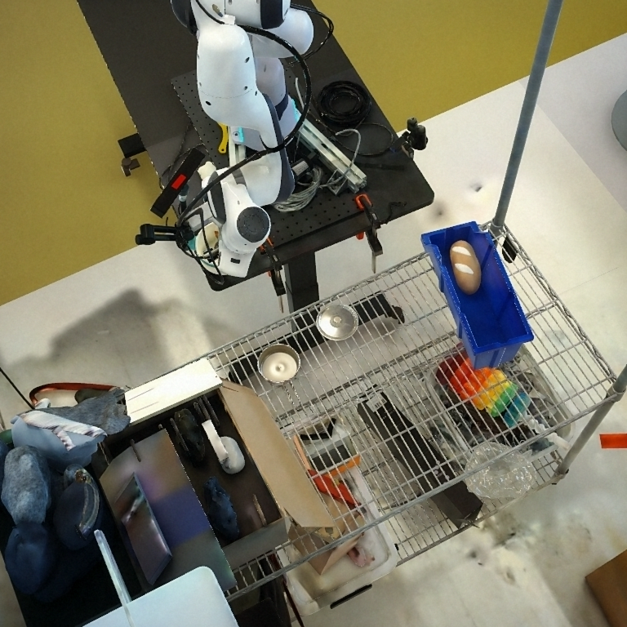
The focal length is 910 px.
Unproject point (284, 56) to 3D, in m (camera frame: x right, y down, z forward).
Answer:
(-0.064, -0.564, 1.991)

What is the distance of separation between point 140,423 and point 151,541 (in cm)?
29.0

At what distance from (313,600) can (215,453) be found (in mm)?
661

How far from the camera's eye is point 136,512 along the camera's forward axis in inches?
65.13

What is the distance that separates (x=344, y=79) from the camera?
2433 mm

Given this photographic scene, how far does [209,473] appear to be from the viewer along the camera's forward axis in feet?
5.90

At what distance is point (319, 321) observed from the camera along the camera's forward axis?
7.015 feet

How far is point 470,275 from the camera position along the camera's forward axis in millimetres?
2115

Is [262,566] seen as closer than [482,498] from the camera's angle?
Yes

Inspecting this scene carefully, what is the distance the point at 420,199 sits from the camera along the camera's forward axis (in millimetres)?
2245

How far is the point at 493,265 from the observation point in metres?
2.07

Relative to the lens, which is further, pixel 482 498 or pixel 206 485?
pixel 482 498

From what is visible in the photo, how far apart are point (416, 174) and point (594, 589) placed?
1242 millimetres

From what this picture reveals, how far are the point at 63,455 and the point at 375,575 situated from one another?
94.0 centimetres

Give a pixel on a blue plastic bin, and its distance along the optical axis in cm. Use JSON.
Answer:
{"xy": [490, 331], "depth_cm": 210.9}

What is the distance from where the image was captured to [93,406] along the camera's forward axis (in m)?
1.83

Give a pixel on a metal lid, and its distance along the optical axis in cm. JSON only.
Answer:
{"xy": [330, 317], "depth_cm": 213.8}

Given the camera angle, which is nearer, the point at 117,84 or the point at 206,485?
the point at 206,485

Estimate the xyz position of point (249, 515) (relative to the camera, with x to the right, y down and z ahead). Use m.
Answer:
(-0.124, 0.392, 1.758)
